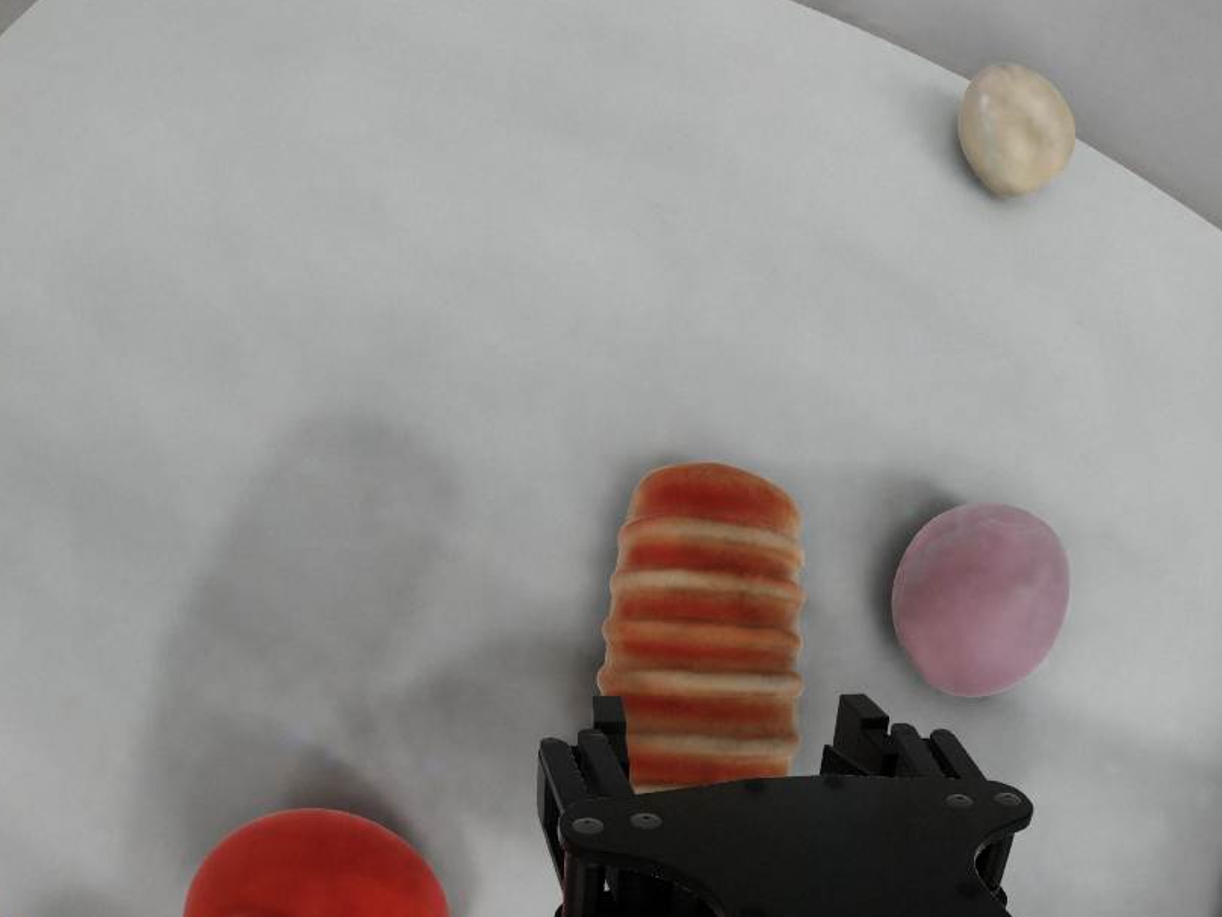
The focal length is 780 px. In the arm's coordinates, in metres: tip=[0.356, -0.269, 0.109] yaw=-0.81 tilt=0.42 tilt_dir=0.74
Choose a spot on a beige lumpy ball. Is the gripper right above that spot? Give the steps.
Beige lumpy ball: at (1014, 106)
Going straight down, the gripper lands at: (715, 733)
Gap right in the image ≈ 0.150 m
Gap up in the image ≈ 0.258 m
Image right, in the arm's axes = (cos(yaw), sin(yaw)) = (cos(-0.81), sin(-0.81)) = (0.689, -0.724)
Image up, in the arm's axes = (-sin(yaw), cos(yaw)) = (0.724, 0.689)
Move = gap right * image right + gap up * image up = 0.150 * (0.689, -0.724) + 0.258 * (0.724, 0.689) = (0.290, 0.069) m
New position = tip + move = (0.356, -0.269) + (0.290, 0.069) = (0.646, -0.200) m
Distance to move = sqrt(0.290^2 + 0.069^2) = 0.298 m
Lined up (within 0.02 m)? 0.298 >= 0.02, so no
